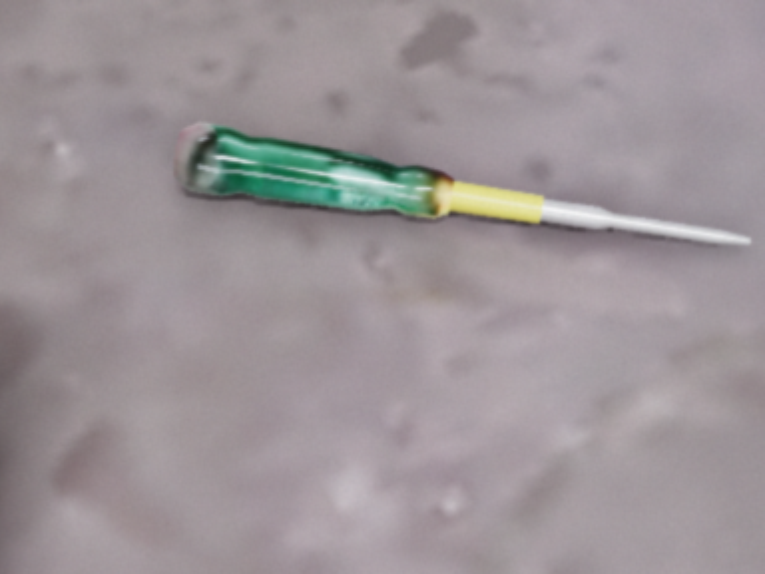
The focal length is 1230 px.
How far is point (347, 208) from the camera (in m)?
0.38
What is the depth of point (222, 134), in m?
0.37
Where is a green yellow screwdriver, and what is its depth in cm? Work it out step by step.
Position in the image: (331, 182)
Edges: (175, 154), (744, 235)
Size in the image = √((744 − 175)² + (235 − 154)²) = 575 px
True size ≈ 17.1 cm
Depth = focal length × true size ÷ size in the image = 1230 × 17.1 ÷ 575 = 36.6 cm
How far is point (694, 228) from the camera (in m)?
0.36
